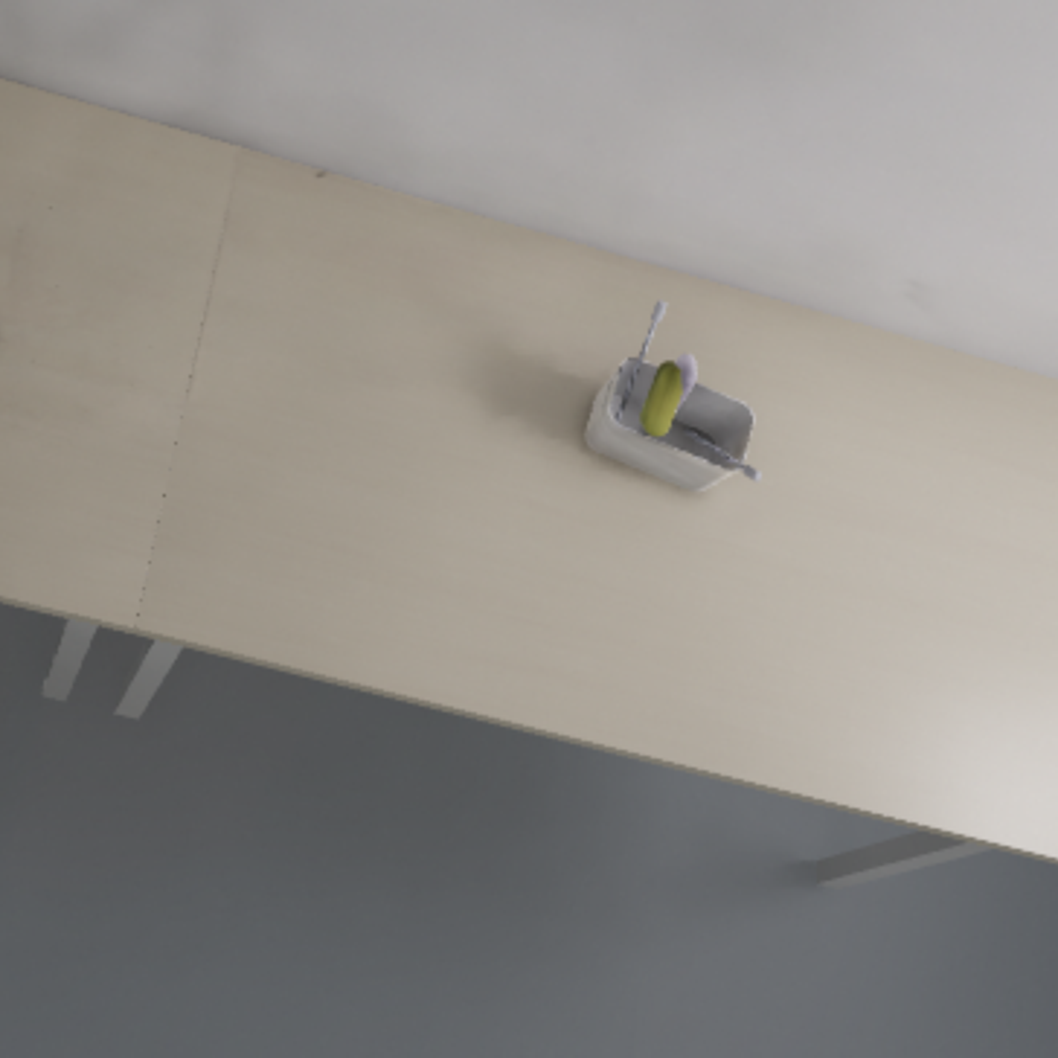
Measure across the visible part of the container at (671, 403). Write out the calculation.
True size ≈ 19.7 cm
Edge pixels: (618, 369), (746, 452)
Apparent size = √((746 - 618)² + (452 - 369)²) = 153 px
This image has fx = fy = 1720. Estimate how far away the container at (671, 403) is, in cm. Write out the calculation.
Depth = focal length × true size / apparent size = 1720 × 19.7 / 153 = 221.5 cm
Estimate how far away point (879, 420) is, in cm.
240.8
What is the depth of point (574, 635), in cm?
218.2
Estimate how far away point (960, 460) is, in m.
2.414
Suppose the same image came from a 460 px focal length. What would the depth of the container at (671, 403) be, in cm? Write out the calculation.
Depth = focal length × true size / apparent size = 460 × 19.7 / 153 = 59.2 cm
